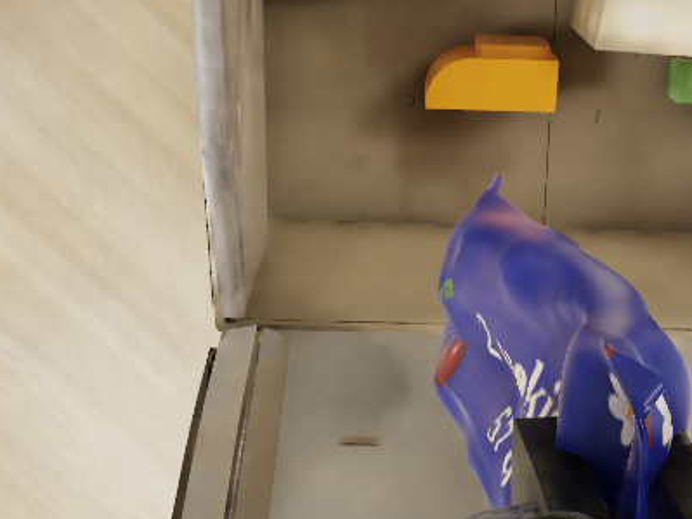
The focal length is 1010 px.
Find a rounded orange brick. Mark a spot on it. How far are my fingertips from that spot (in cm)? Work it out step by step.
Where the fingertips would meet: pixel (595, 461), depth ≈ 16.2 cm
Rounded orange brick: pixel (463, 85), depth ≈ 37.2 cm
Ahead = object depth − fingertip depth = 37.2 − 16.2 = 21.0 cm
Right of the fingertips ≈ -0.2 cm
Down from the fingertips ≈ -8.5 cm
Total distance = √(ahead² + right² + down²) = √(21.0² + (-0.2)² + (-8.5)²) = 22.7 cm
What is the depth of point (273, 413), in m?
0.29
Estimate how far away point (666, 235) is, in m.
0.42
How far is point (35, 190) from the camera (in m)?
0.43
